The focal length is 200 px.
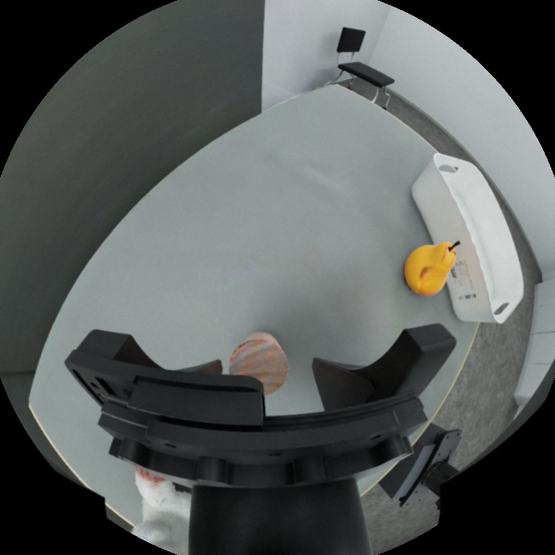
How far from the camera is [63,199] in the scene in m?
0.461

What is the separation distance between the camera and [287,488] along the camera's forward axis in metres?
0.030

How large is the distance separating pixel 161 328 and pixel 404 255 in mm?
362

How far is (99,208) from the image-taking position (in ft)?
2.218

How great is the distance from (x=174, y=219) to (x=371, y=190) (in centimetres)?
31.1

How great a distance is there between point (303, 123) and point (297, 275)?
1.009 feet

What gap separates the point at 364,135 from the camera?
0.326 meters

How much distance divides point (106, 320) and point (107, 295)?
0.124 feet

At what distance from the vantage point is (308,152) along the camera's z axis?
29.9 cm

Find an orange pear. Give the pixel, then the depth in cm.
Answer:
[437, 261], 19.5 cm

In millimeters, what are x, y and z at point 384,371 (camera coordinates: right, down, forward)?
(39, 34, 61)

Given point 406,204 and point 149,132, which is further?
point 149,132

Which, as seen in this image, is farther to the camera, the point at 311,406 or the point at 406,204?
the point at 406,204

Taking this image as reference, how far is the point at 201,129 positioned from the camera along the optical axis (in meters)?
0.881

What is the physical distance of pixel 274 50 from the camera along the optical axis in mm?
747

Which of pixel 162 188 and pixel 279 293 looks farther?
pixel 162 188

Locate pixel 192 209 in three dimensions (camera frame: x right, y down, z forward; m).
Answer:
(-0.122, -0.098, 0.263)

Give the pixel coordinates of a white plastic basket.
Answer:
(461, 204)

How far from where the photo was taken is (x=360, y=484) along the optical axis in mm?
187

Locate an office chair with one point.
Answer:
[373, 79]
